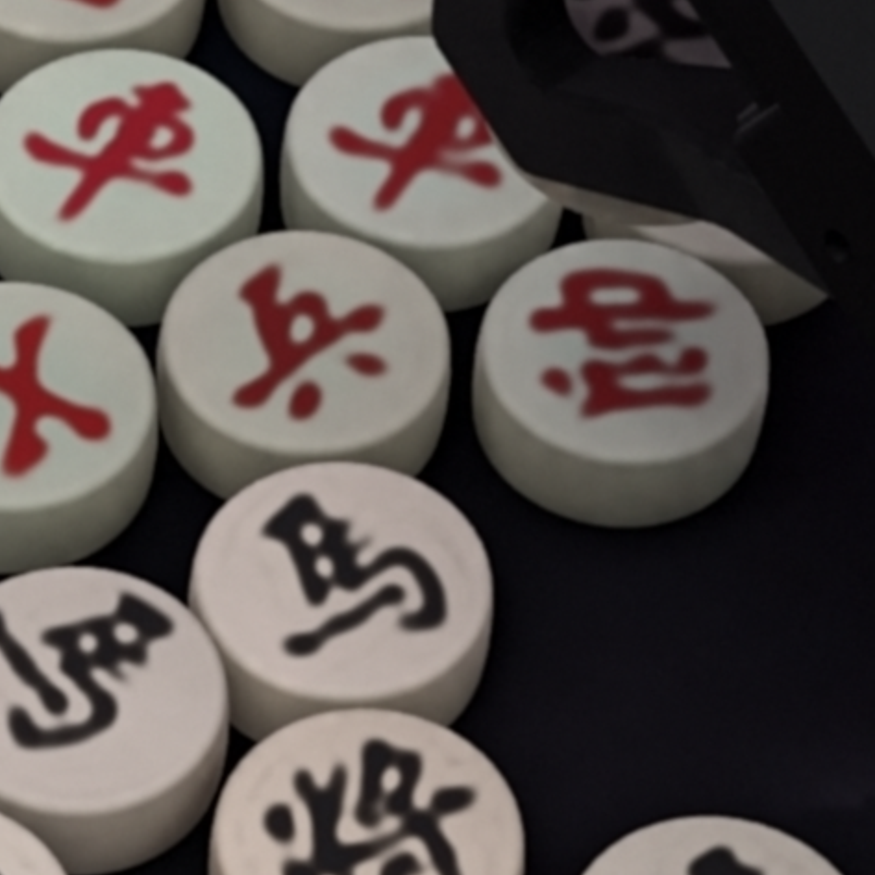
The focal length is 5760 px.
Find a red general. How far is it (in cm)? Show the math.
Position in the image: (603, 400)
Opposite edges: (473, 383), (767, 383)
Span in pixels = 767 - 473 = 294 px
Physical span ~ 2.7 cm
Distance from the camera = focal length * physical span / span in pixels = 5760 * 2.7 / 294 = 52.9 cm
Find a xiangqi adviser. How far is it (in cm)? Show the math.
Position in the image: (39, 459)
Opposite edges: (9, 283), (9, 573)
Span in pixels = 573 - 283 = 290 px
Physical span ~ 2.8 cm
Distance from the camera = focal length * physical span / span in pixels = 5760 * 2.8 / 290 = 55.6 cm
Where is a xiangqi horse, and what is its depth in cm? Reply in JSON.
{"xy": [132, 692], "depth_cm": 49.6}
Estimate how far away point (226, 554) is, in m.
0.506
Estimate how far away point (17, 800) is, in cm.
48.9
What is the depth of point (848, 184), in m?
0.344
